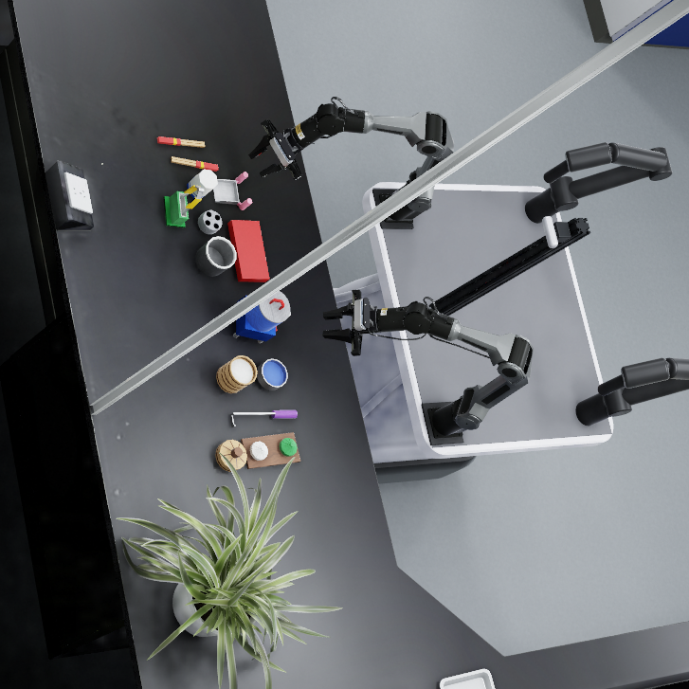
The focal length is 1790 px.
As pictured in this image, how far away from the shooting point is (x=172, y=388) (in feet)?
13.834

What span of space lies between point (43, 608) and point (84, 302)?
968 millimetres

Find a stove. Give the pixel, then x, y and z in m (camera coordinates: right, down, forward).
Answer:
(252, 325), at (-0.221, -0.046, 4.312)

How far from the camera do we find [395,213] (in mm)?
4720

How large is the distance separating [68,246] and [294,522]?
0.843m

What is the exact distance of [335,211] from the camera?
223.94 inches

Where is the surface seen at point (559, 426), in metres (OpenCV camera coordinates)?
(0.581, 0.223, 4.840)

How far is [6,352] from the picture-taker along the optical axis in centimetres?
490.0

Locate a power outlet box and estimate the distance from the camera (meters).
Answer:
(68,208), 4.145 meters

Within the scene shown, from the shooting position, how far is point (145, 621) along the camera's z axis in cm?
398.1

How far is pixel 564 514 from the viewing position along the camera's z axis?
5790 mm

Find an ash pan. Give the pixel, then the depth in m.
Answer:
(226, 192), 4.485 m

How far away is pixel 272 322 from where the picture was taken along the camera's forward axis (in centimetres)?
427.6

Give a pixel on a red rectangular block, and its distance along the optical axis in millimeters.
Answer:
(241,237), 4441 millimeters

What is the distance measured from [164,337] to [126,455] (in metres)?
0.320

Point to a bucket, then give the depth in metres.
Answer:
[210, 253], 4.397 metres

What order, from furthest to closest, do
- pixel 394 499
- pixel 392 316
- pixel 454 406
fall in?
1. pixel 394 499
2. pixel 454 406
3. pixel 392 316

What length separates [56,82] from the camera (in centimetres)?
432.3

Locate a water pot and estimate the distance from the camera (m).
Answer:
(273, 371), 4.363 m

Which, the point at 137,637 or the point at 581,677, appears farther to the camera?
the point at 581,677

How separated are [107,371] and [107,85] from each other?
2.456ft

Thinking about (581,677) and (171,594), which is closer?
(171,594)

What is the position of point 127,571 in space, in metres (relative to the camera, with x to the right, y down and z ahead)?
(-0.484, 0.506, 3.998)
